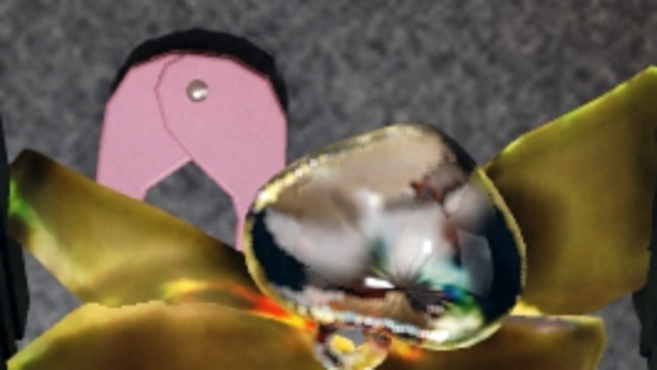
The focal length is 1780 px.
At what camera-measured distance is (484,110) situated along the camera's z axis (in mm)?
210

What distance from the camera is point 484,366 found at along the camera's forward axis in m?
0.13

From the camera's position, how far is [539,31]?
20.8 cm

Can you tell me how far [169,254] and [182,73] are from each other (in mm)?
84

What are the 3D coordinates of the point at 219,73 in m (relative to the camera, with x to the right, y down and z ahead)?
(-0.013, -0.013, 0.204)

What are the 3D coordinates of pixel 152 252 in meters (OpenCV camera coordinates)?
(-0.012, 0.005, 0.121)

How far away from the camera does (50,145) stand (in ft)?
0.69

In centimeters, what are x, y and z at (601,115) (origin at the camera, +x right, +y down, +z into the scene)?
(1.8, -0.5, 11.9)

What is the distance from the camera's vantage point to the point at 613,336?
21.5 cm

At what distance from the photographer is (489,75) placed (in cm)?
20.9

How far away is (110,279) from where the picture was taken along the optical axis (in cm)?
12.0

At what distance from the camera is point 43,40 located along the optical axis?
208 millimetres

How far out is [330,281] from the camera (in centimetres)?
10.7
